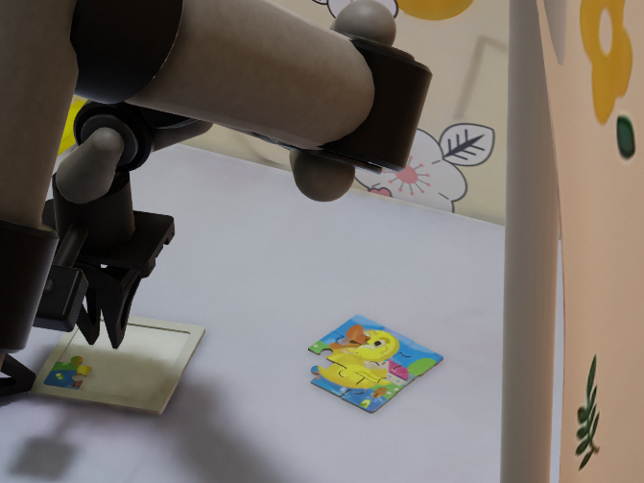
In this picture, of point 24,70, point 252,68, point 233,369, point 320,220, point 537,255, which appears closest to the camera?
point 537,255

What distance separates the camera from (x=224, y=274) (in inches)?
71.06

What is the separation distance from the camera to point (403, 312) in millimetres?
1754

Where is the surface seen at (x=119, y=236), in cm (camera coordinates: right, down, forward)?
(-14.6, -0.3, 160.0)

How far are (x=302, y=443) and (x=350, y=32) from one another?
1.503 ft

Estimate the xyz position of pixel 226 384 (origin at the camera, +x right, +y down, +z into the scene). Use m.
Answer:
(-0.073, 0.109, 1.684)

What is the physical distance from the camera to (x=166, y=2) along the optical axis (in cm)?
107.5

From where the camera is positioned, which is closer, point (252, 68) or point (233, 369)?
point (252, 68)

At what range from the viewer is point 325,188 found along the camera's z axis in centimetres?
125.4

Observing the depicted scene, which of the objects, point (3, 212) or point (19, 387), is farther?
point (19, 387)

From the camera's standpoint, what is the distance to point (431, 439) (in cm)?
162.4

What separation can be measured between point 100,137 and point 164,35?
17.94 inches

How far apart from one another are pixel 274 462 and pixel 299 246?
0.906 ft

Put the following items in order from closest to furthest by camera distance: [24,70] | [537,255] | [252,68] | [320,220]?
1. [537,255]
2. [24,70]
3. [252,68]
4. [320,220]

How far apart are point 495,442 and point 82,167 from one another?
362mm

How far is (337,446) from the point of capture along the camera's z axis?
1620 mm

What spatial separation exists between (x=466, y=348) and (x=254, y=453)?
201 millimetres

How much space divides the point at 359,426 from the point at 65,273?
9.96 inches

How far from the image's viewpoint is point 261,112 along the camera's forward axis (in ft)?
3.807

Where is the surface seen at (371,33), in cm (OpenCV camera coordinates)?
(2.8, -11.8, 125.1)

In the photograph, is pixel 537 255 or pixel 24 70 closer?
pixel 537 255

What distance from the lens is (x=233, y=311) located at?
69.36 inches

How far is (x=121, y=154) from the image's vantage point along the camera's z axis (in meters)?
1.539
